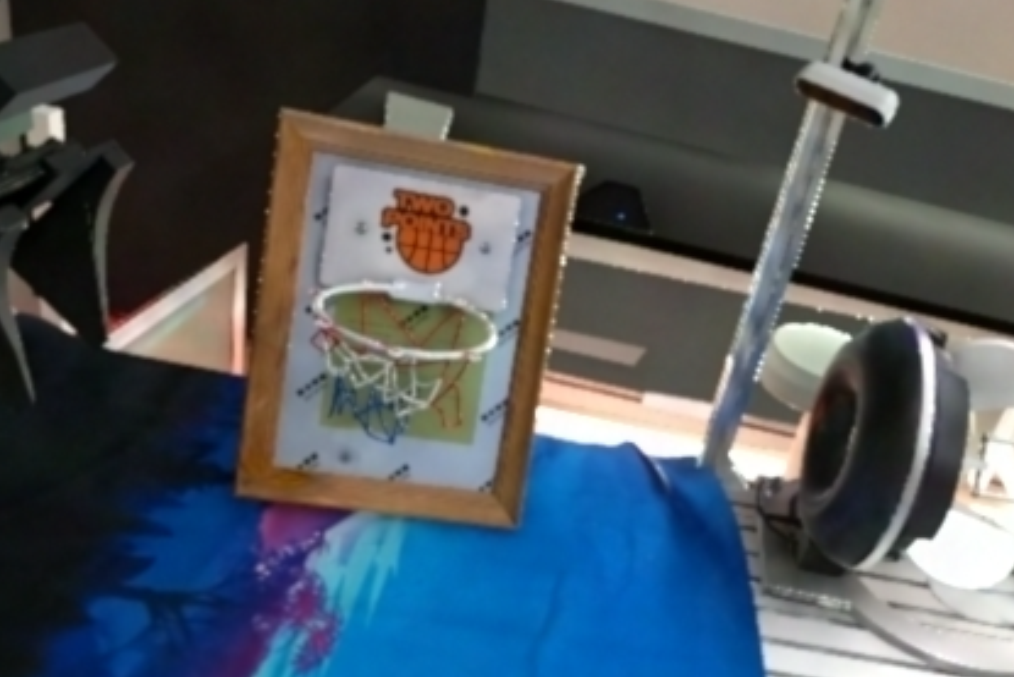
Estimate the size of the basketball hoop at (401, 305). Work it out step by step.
True size ~ 34.6 cm
Edge pixels: (365, 510), (432, 137)
Size in pixels = sqrt((432 - 365)**2 + (510 - 137)**2) = 379 px
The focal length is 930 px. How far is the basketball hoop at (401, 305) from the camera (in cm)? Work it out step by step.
Distance = focal length * true size / size in pixels = 930 * 34.6 / 379 = 84.9 cm
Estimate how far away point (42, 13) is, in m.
2.056
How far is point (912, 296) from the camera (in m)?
1.691
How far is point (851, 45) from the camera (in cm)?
82.7
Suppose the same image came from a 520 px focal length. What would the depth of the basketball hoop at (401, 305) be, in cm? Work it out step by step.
Distance = focal length * true size / size in pixels = 520 * 34.6 / 379 = 47.5 cm
